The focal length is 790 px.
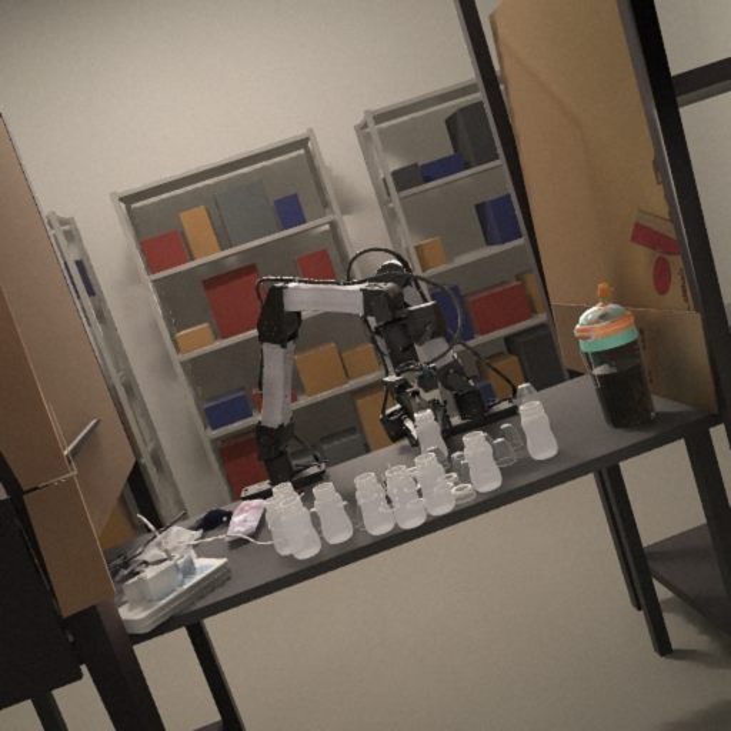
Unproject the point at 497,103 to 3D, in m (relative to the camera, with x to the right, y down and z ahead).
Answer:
(0.333, -0.660, 2.002)

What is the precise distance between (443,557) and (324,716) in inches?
35.31

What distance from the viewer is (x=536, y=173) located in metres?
1.93

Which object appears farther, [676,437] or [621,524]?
[621,524]

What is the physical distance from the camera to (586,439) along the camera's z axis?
58.67 inches

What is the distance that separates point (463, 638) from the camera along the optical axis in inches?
93.88

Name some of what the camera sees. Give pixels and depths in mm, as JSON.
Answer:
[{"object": "frosted white bottle", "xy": [538, 427], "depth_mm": 1438}]

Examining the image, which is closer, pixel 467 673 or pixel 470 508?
pixel 470 508

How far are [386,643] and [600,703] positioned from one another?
0.79 metres

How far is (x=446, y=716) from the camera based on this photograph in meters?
2.05

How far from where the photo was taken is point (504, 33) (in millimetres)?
1892

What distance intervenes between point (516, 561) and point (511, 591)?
20.6 centimetres

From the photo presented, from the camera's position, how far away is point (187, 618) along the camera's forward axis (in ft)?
4.32

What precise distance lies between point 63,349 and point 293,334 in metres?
0.48

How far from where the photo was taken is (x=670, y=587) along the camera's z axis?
2.04 metres

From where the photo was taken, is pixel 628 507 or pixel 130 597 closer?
pixel 130 597

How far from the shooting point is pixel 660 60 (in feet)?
4.15

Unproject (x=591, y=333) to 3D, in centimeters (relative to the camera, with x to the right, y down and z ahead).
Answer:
(41.0, -5.8, 144.0)
